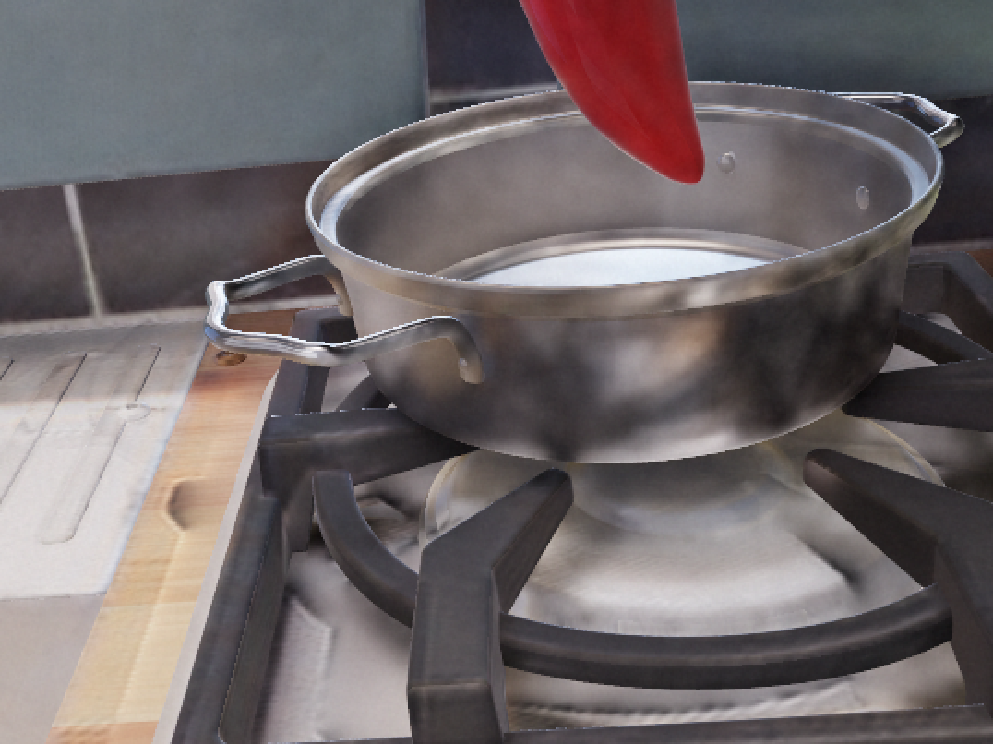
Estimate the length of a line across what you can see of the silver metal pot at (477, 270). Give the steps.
Real size: about 9.4 cm
Opposite edges: (258, 272), (906, 272)
Size in pixels = 906 - 258 = 648 px
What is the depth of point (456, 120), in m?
0.258
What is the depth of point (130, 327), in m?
0.339
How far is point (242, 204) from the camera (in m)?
0.329
